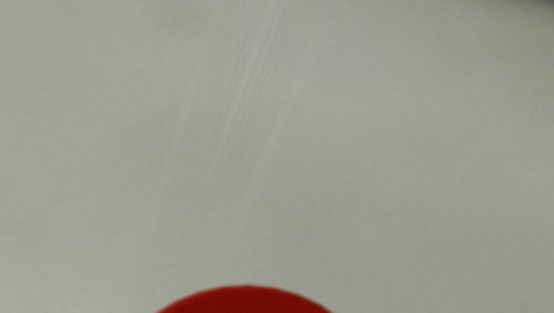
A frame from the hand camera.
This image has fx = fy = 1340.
### Is point (109, 228) more than 30 centimeters from where the picture was taken? Return a boolean.
True

### please estimate depth for point (60, 205)
(in cm)
56.7 centimeters.

### What distance separates point (165, 284) from the camera? (in cm)
53.8 centimeters.

### How far does the camera sit from point (357, 106)? (in cm)
60.1 centimeters.

### Give the depth of point (203, 175) relative to the camera. (in cm)
57.6 centimeters.

### camera to point (28, 200) distance pls
(in cm)
57.0 centimeters.

### Say whether point (163, 252) is located less than 30 centimeters from the camera that shot this. Return a boolean.
False

